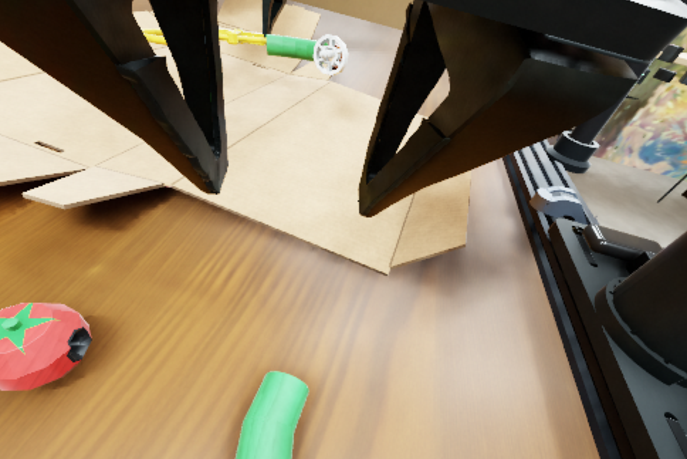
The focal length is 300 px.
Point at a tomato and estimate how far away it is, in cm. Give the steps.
Location: (6, 353)
Opposite edges: (29, 302), (29, 389)
Apparent span = 389 - 302 = 87 px
Actual span ≈ 3.4 cm
Depth = focal length × actual span / apparent span = 300 × 3.4 / 87 = 11.7 cm
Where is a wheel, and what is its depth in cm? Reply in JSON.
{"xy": [331, 37], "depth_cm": 28.9}
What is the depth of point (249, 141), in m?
0.28
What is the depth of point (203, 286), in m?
0.18
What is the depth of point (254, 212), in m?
0.22
